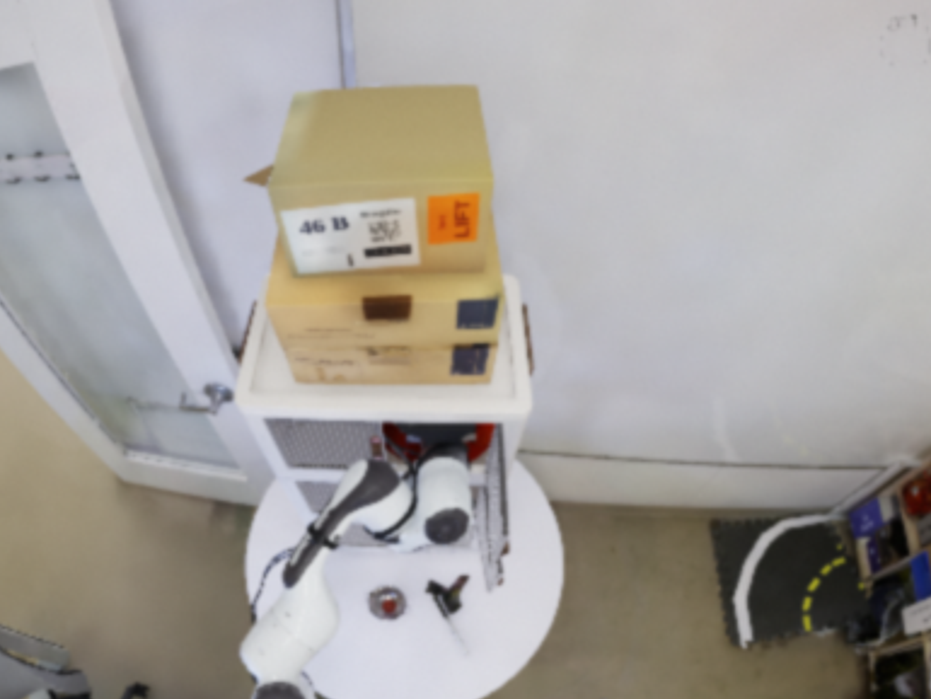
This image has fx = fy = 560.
The cardboard box seen at (368, 180) measures 26.6 centimetres across.
Given the cardboard box seen at (368, 180) and the brown cardboard box seen at (395, 361), the farther one from the lens is the brown cardboard box.
